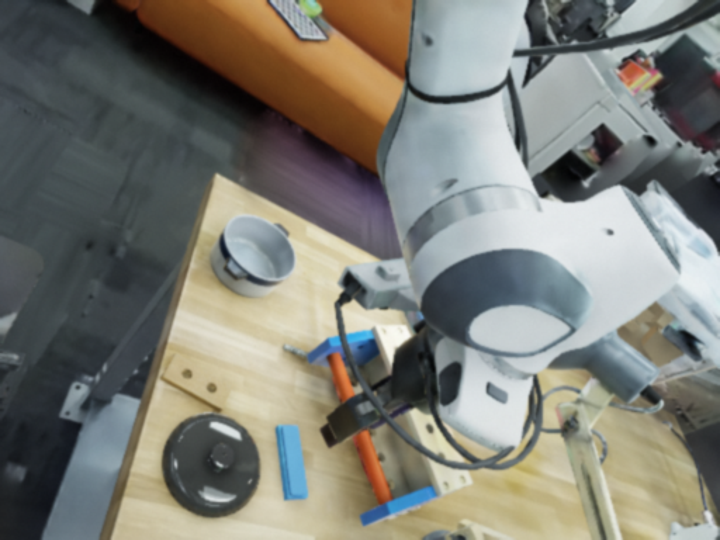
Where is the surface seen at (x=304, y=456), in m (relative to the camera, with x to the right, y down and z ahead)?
(-0.076, 0.256, 0.729)

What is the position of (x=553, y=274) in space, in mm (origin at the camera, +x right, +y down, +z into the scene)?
(107, 3, 295)

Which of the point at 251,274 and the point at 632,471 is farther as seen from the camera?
the point at 632,471

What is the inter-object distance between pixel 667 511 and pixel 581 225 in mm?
1281

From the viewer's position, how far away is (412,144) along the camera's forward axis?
0.352m

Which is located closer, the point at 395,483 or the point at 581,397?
the point at 581,397

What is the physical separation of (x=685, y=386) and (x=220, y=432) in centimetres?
165.2

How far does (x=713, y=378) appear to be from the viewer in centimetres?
171.1

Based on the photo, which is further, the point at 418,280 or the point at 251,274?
the point at 251,274

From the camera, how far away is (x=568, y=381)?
4.360 feet

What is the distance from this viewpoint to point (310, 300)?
2.992 ft

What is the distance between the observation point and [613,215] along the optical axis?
32.2 cm

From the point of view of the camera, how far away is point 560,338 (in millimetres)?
335

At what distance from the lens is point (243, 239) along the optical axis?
886mm

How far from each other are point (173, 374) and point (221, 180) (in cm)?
40.1

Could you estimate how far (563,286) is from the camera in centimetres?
30.2

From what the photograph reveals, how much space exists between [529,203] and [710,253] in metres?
1.487

